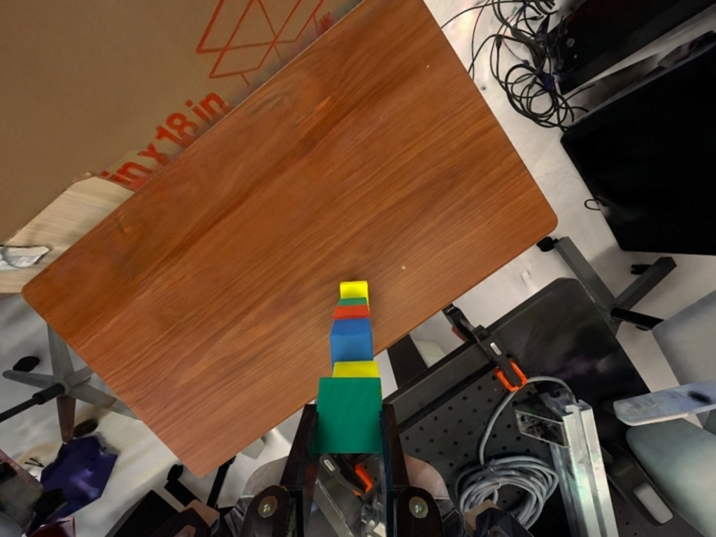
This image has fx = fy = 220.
Along the camera's viewing axis, the green block at column 347, row 413 is 9.7 centimeters out.
The coiled grey cable at column 477, row 484 and the green block at column 347, row 413 are 35.2 centimeters apart.
Between the spot at pixel column 310, row 526 and the coiled grey cable at column 477, row 484, the one closer to the camera is the coiled grey cable at column 477, row 484.
The distance between the lens and the spot at pixel column 668, row 341 is 60.7 centimeters.
